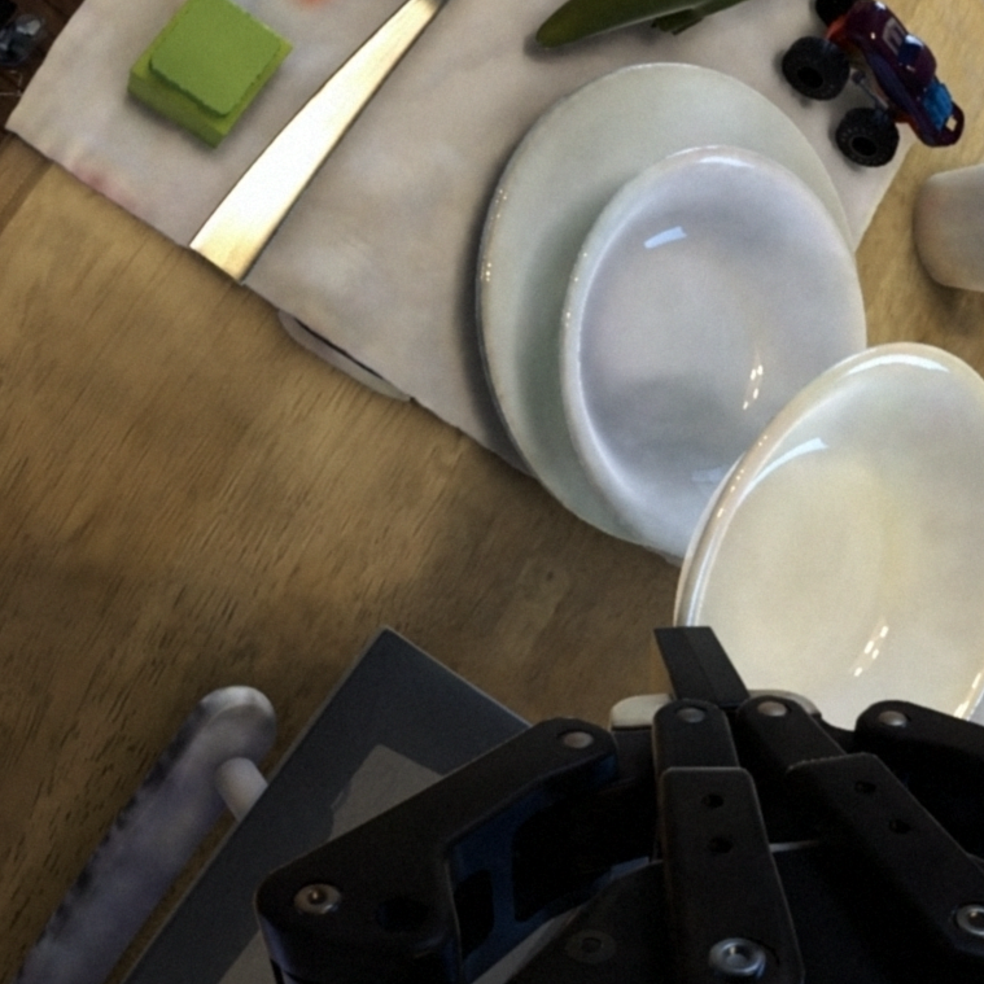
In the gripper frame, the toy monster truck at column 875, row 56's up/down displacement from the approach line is 18.0 cm up.
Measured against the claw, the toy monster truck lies right.
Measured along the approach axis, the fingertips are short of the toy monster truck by 15.1 cm.
